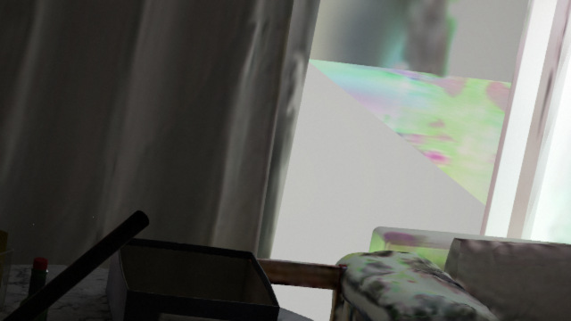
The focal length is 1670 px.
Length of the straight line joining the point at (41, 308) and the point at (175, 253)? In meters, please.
1.29 meters.
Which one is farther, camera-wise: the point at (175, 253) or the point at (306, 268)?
The point at (306, 268).
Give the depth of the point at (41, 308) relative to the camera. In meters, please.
1.88 meters.
